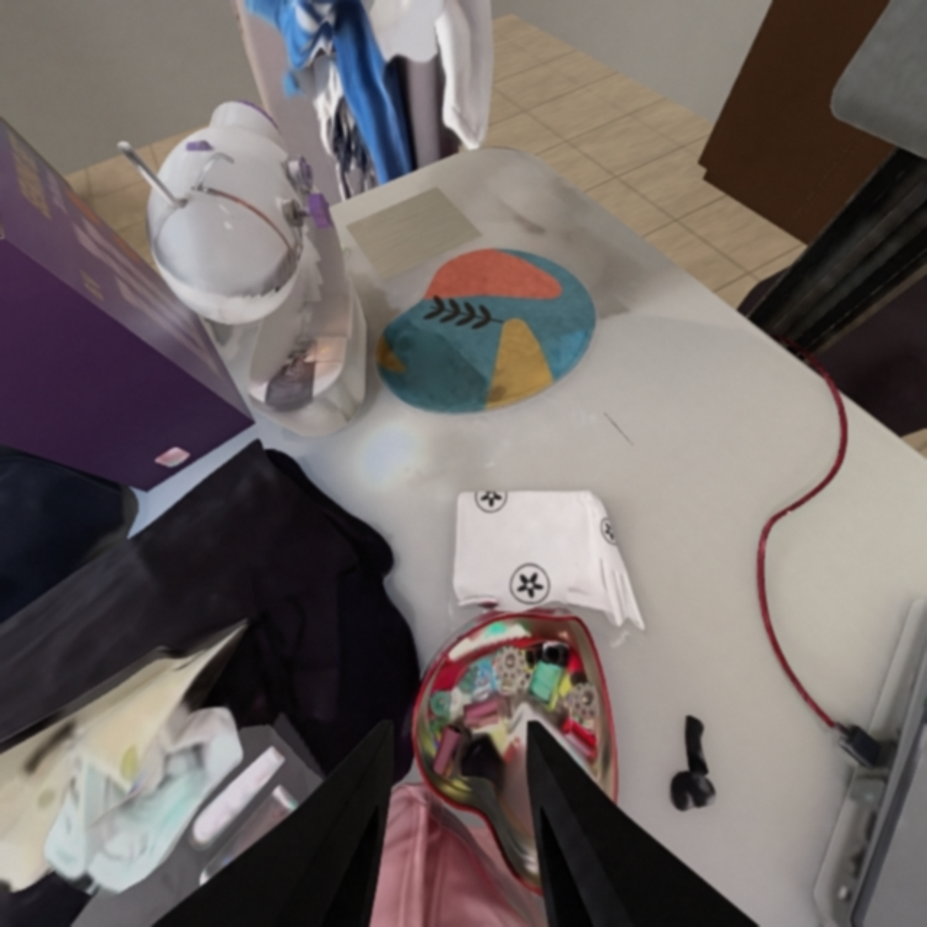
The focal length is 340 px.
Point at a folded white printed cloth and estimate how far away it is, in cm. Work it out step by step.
Position in the image: (514, 565)
Endpoints: (454, 546), (621, 560)
Apparent span = √((621 − 454)² + (560 − 546)²) = 168 px
True span ≈ 12.9 cm
Distance = focal length × true span / apparent span = 340 × 12.9 / 168 = 26.1 cm
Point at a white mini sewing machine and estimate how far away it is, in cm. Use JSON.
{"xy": [259, 206], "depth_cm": 20.5}
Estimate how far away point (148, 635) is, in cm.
17.7
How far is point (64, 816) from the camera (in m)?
0.173
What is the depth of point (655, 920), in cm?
3.4
